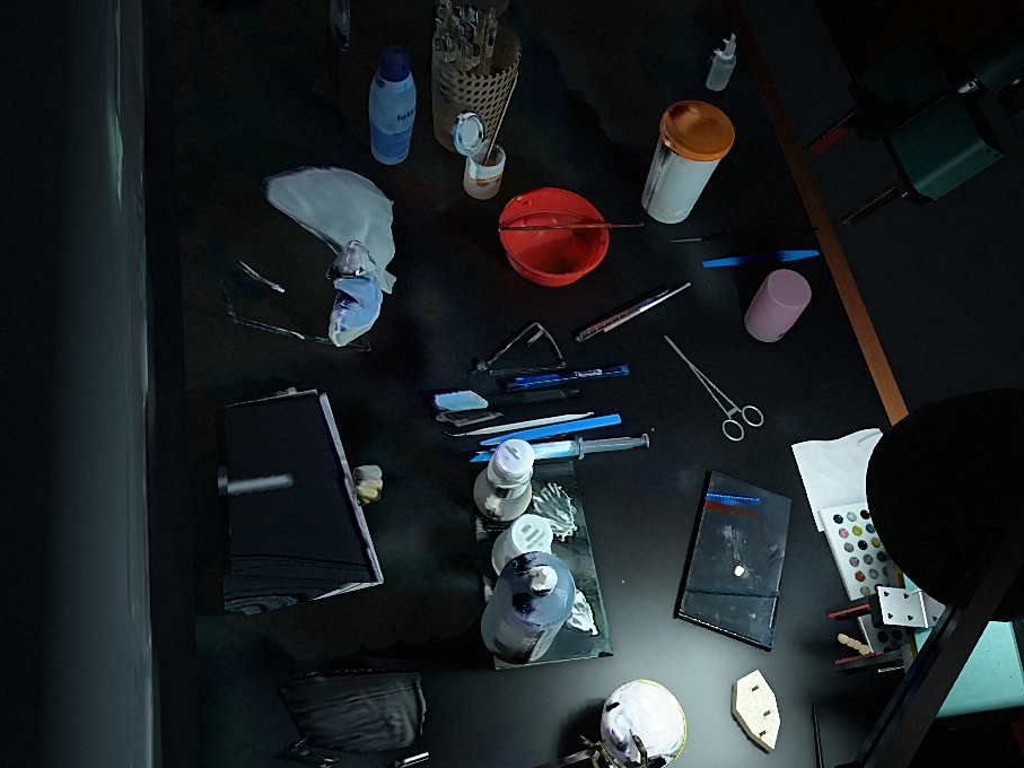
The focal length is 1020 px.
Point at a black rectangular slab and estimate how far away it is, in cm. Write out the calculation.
Position in the image: (738, 613)
Edge pixels: (692, 550), (782, 571)
Span in the image = √((782 − 692)² + (571 − 550)²) = 92 px
Real span ≈ 8.4 cm
Distance = focal length × real span / span in the image = 1020 × 8.4 / 92 = 93.1 cm
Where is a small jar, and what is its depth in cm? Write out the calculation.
Position in the image: (475, 186)
Edge pixels: (471, 108), (490, 197)
Span in the image = √((490 − 471)² + (197 − 108)²) = 91 px
Real span ≈ 10.0 cm
Distance = focal length × real span / span in the image = 1020 × 10.0 / 91 = 112.1 cm
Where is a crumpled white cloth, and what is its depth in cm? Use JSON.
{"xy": [364, 218], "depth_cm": 100.6}
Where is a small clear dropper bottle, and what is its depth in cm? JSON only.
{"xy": [718, 61], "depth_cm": 119.9}
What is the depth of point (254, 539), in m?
0.84
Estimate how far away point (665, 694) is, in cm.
80.2
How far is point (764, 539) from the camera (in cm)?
92.8
